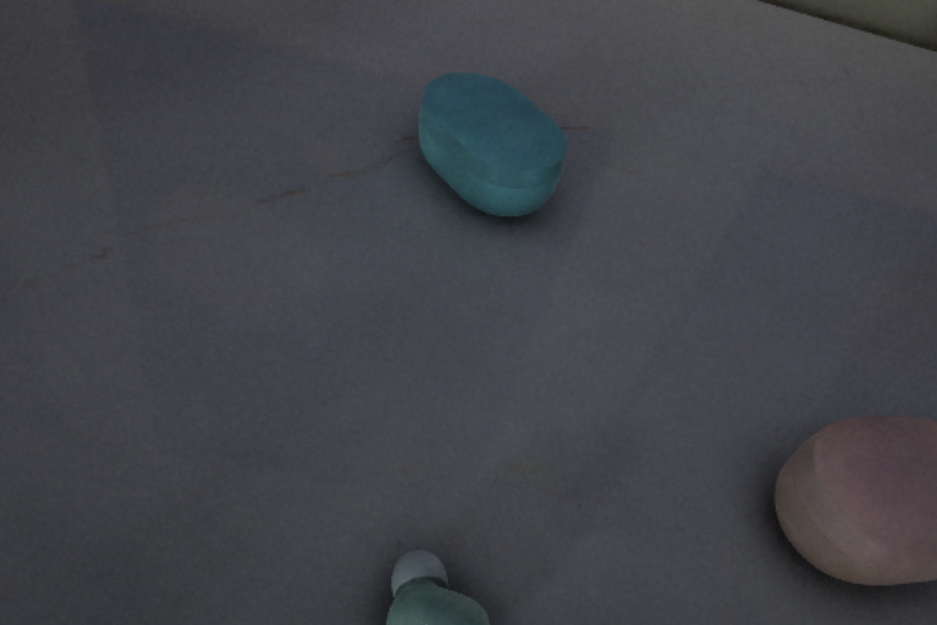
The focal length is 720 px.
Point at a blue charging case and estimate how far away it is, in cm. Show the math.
Position in the image: (486, 115)
Edge pixels: (425, 87), (550, 194)
Span in the image = sqrt((550 - 425)^2 + (194 - 87)^2) = 165 px
Real span ≈ 5.9 cm
Depth = focal length * real span / span in the image = 720 * 5.9 / 165 = 25.7 cm
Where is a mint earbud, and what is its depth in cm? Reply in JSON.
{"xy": [448, 620], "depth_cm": 14.4}
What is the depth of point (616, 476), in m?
0.20
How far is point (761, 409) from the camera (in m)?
0.23
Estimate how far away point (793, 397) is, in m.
0.23
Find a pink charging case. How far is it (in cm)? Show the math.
Position in the image: (936, 488)
Edge pixels: (888, 415), (905, 583)
Span in the image = sqrt((905 - 888)^2 + (583 - 415)^2) = 169 px
Real span ≈ 4.3 cm
Depth = focal length * real span / span in the image = 720 * 4.3 / 169 = 18.3 cm
